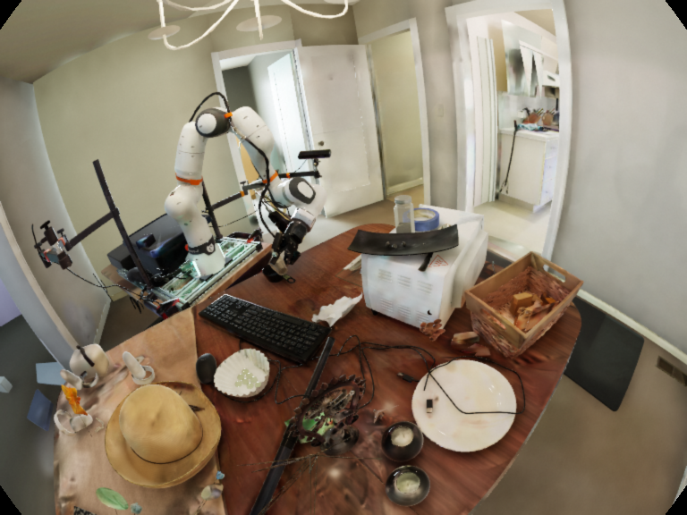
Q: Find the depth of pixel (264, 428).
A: About 522 mm.
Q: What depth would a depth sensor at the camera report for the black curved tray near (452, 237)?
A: About 625 mm.
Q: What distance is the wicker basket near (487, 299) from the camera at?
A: About 672 mm.
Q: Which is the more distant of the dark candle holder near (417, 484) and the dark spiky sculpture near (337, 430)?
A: The dark spiky sculpture.
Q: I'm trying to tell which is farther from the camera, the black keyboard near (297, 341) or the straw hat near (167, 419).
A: The black keyboard.
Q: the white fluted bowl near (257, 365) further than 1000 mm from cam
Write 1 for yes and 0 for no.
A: 0
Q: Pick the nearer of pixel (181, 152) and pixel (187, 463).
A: Pixel (187, 463).
